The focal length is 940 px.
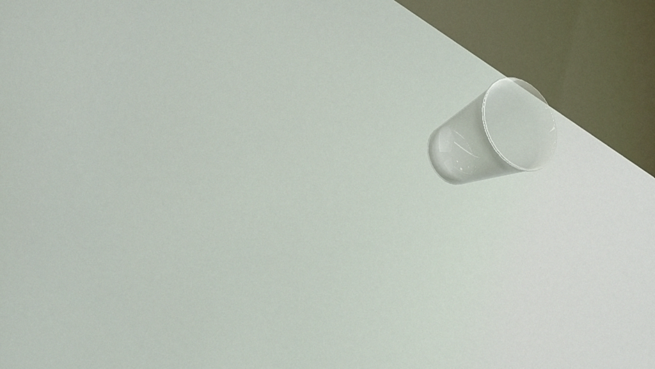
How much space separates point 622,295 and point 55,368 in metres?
0.647

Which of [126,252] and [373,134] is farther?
[373,134]

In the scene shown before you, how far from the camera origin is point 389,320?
2.937ft

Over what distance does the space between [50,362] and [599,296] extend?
61.3 centimetres

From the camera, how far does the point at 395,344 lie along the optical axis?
89.1 centimetres

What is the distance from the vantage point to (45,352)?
28.35 inches

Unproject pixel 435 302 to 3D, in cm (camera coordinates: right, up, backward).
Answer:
(10.7, -11.6, -93.0)

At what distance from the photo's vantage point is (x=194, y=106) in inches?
33.25

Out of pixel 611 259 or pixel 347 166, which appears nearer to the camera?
pixel 347 166

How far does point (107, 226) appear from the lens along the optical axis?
773 millimetres

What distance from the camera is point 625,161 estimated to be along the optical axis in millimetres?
1137

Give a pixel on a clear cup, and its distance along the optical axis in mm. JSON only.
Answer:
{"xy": [505, 147], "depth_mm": 972}

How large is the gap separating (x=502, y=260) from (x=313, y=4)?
330mm

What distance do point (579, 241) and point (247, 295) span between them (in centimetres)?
42.6

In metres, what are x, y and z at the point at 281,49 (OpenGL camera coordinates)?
(-0.044, 0.130, -0.912)

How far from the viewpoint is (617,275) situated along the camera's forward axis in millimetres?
1077

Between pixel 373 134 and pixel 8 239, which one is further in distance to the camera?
pixel 373 134

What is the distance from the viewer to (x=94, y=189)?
0.775 metres
